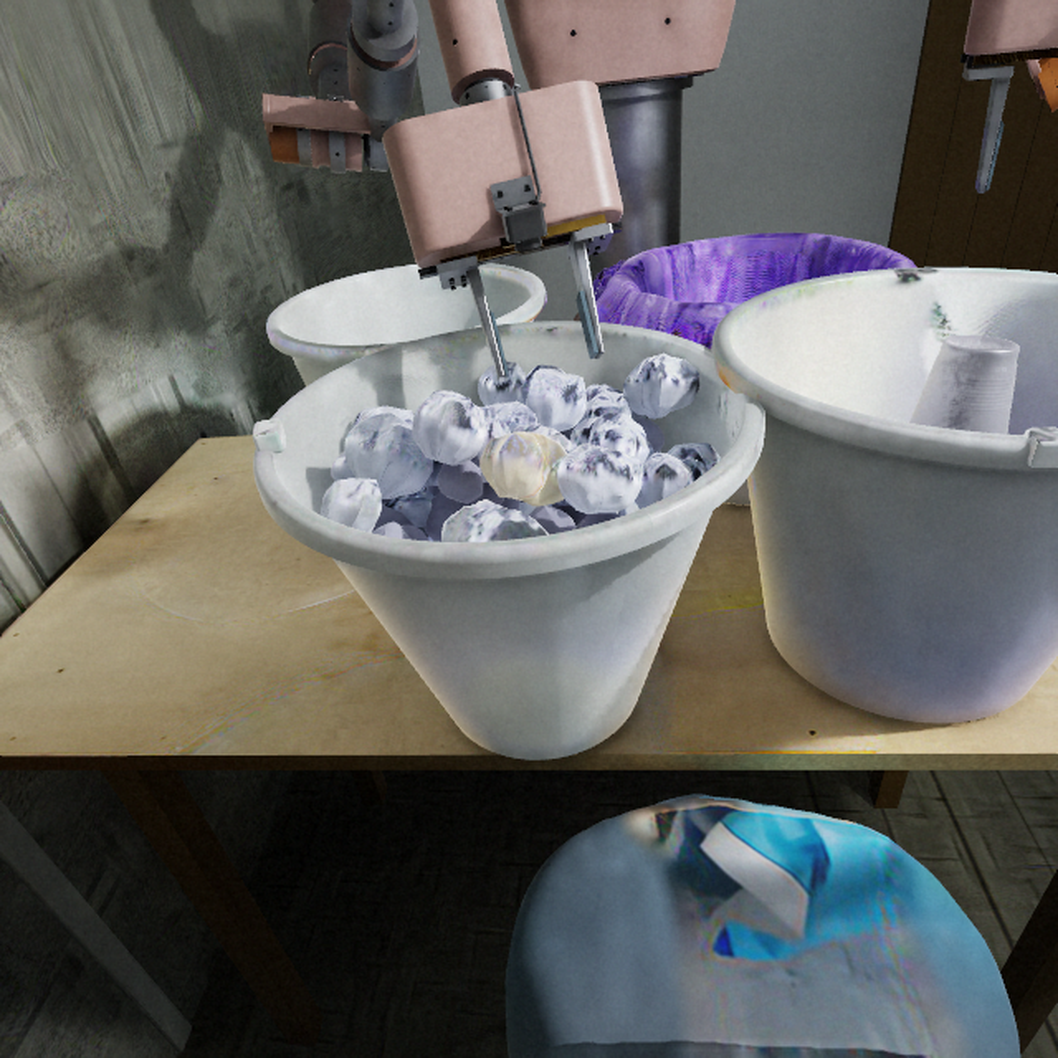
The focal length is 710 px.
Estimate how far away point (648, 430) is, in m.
0.49
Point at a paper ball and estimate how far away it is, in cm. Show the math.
Location: (552, 405)
Edges: (529, 391), (586, 409)
Size in the image = √((586 - 529)² + (409 - 391)²) = 60 px
Physical size ≈ 4.0 cm
Distance from the camera = focal length · physical size / size in the image = 710 · 4.0 / 60 = 47.3 cm
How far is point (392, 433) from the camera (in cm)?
42.4
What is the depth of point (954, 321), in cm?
56.8
